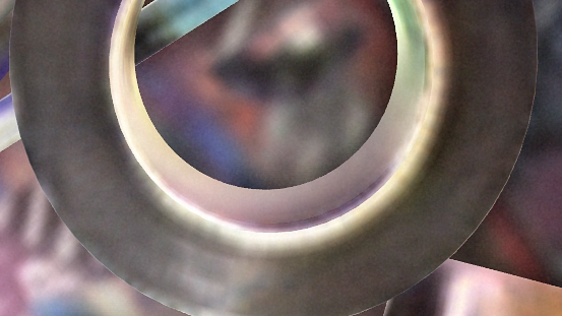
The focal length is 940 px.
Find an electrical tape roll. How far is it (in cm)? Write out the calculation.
Location: (70, 52)
Edges: (16, 119), (530, 119)
Size in pixels = 530 - 16 = 514 px
Physical size ≈ 6.0 cm
Depth = focal length * physical size / size in pixels = 940 * 6.0 / 514 = 11.0 cm
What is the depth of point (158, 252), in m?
0.113
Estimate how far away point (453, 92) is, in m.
0.108
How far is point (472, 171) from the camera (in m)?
0.110
